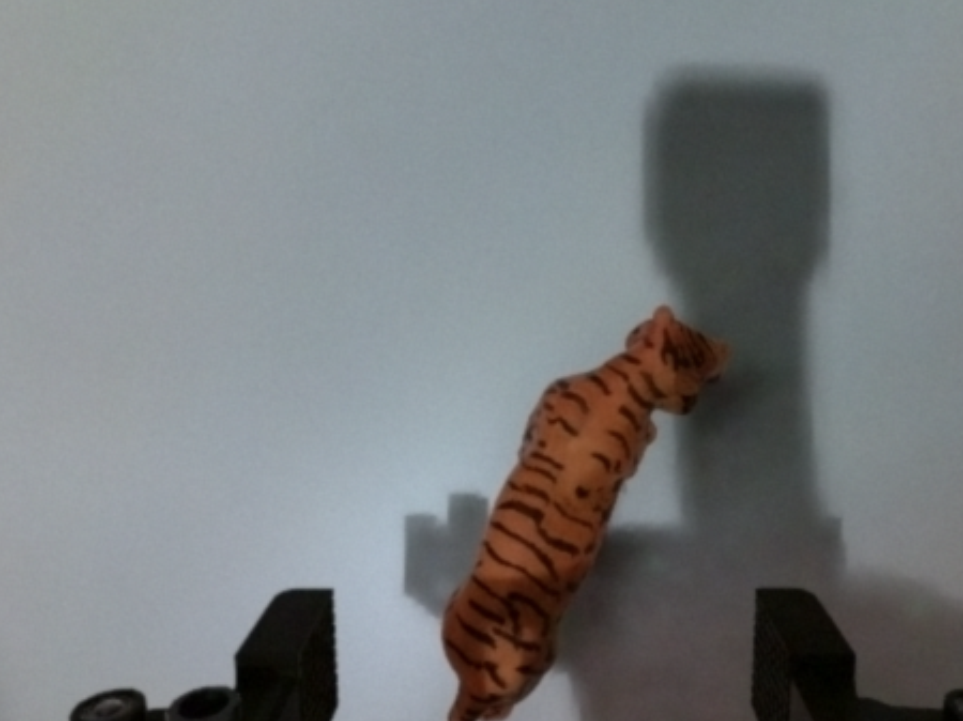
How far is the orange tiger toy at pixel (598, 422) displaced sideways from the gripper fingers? Right by 1.0 centimeters.
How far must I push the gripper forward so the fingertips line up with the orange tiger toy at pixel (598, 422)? 5.2 centimeters.
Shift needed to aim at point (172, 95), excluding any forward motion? Left by 10.6 centimeters / up by 9.2 centimeters.
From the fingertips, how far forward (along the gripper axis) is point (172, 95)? 13.9 centimeters.
